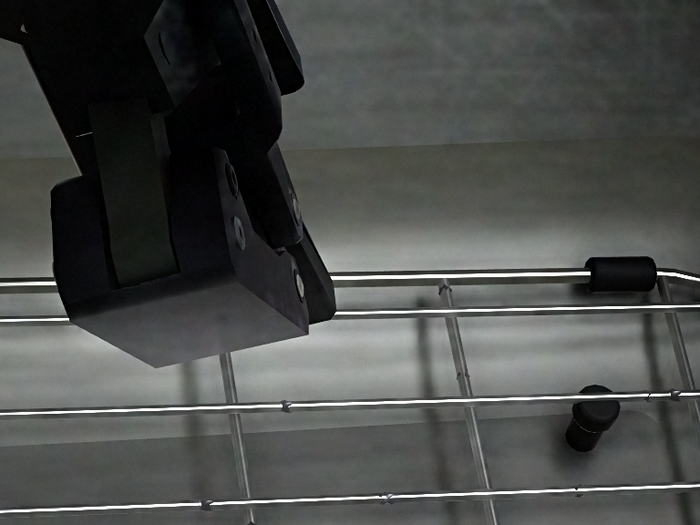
I need the depth offset of the spot at pixel (x=478, y=228) relative to the spot at pixel (x=9, y=8), please.

349mm

If I'm looking through this camera, how far away is the sink rack at (x=642, y=272)?

764mm

Is the distance from the camera to the spot at pixel (x=232, y=423) smaller than the distance from the camera to the spot at pixel (x=169, y=221)? Write 1 for yes and 0 for no.

0

